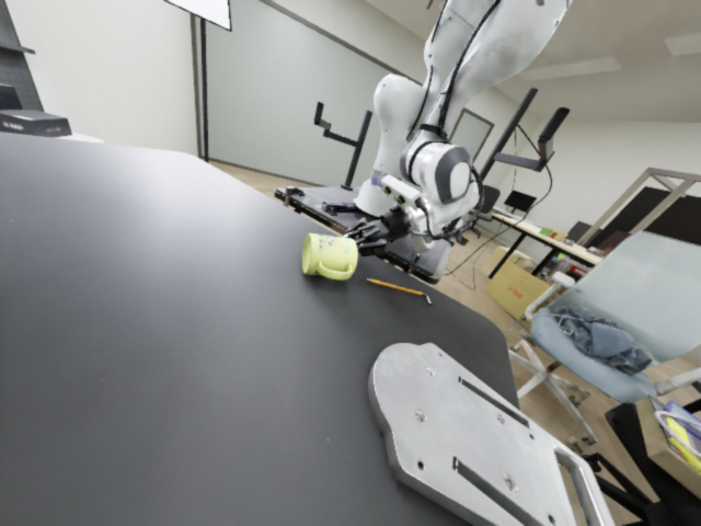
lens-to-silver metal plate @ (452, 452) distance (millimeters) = 223
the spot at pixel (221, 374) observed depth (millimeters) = 236
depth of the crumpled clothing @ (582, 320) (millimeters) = 1113
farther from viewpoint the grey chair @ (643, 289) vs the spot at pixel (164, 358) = grey chair @ (643, 289)
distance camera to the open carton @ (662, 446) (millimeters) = 660
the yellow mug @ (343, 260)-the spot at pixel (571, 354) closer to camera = yellow mug @ (343, 260)
